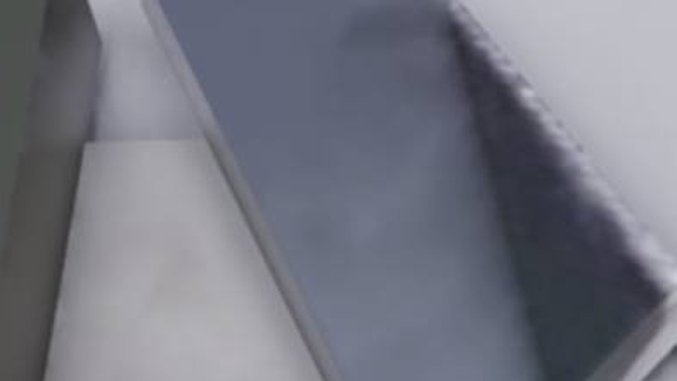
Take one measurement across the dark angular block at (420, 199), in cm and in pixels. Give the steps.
Real size ≈ 5.8 cm
Edge pixels: (270, 273), (566, 129)
Size in the image = sqrt((566 - 270)^2 + (273 - 129)^2) = 329 px
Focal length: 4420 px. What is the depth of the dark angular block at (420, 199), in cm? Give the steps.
Distance from the camera = focal length * real size / size in the image = 4420 * 5.8 / 329 = 77.9 cm
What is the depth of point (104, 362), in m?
0.797
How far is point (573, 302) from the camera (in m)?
0.761
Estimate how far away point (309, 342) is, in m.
0.786
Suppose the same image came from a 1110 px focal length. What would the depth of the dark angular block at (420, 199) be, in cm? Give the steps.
Distance from the camera = focal length * real size / size in the image = 1110 * 5.8 / 329 = 19.6 cm
